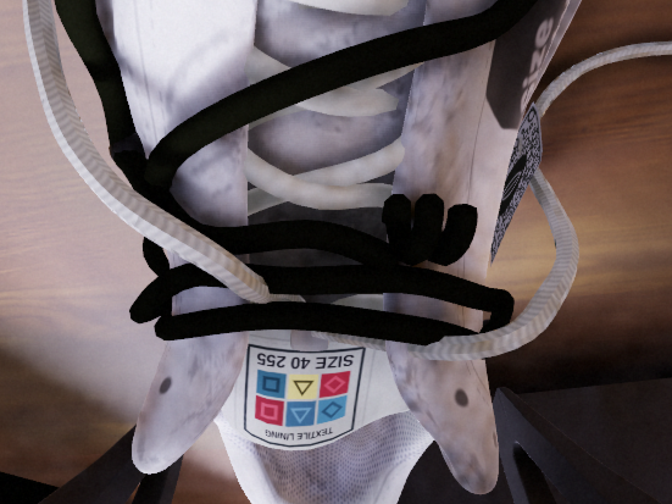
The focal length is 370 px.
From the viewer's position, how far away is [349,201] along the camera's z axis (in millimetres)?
64

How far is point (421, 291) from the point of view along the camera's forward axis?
0.06 m

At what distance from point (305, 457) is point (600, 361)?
25.8 centimetres

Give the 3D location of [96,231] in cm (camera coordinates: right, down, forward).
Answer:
(-11.7, -1.1, 17.8)

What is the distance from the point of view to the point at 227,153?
0.06 m

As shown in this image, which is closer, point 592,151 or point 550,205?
point 550,205

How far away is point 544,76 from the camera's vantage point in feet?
0.41

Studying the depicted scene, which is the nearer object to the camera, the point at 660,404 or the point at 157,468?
the point at 157,468

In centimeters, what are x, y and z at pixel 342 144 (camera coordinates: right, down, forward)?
(0.1, -1.9, 6.6)

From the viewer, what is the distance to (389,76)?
0.06m

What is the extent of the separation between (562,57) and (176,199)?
0.13m

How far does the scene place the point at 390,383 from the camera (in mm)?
107

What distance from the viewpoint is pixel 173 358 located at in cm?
7.6

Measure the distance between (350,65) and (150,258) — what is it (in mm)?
71

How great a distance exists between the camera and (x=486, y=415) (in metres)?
0.09

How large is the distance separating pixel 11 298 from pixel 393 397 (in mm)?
240

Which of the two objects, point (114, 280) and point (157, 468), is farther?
point (114, 280)

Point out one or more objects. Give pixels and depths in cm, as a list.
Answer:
- white shoelace (150,217): 4.9 cm
